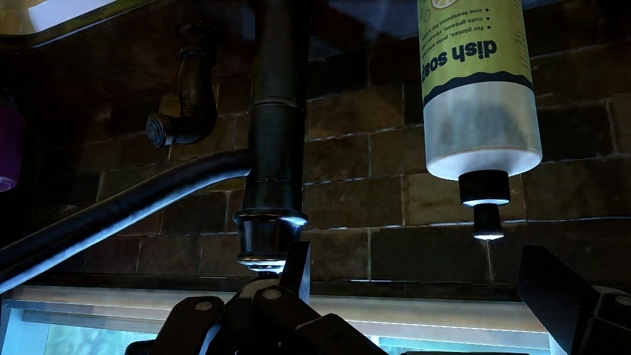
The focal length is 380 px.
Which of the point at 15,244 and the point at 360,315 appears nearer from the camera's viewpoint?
the point at 15,244

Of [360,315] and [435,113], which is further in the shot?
[360,315]

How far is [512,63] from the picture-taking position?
0.210m

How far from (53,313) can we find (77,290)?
0.247 metres

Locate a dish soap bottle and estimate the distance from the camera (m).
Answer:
(484, 95), 0.205 m

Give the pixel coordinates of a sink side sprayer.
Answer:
[198, 120]

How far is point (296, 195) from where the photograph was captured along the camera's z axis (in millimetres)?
292

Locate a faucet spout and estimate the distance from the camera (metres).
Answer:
(50,239), 0.215 metres

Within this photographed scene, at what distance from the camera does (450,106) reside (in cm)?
21.3

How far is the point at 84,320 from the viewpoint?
0.615 meters

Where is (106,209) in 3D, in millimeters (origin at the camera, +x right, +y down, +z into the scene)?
(-126, 19, 232)

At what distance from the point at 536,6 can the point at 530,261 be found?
0.983 ft

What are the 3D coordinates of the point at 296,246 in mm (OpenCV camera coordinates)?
(-7, 27, 147)

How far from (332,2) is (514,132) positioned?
0.219m

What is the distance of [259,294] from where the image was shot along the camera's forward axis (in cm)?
11.0

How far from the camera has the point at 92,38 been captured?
1.342ft

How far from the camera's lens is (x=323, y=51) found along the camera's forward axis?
1.380 feet

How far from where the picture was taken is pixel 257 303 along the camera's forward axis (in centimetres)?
10.6

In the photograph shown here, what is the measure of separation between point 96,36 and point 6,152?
0.175 meters

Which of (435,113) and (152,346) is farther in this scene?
(435,113)
